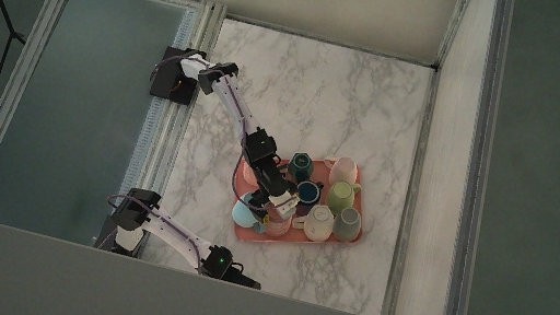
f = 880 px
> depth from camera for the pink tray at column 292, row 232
2.59m
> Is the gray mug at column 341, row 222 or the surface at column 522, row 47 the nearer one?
The gray mug at column 341, row 222
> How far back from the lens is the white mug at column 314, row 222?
2.50m
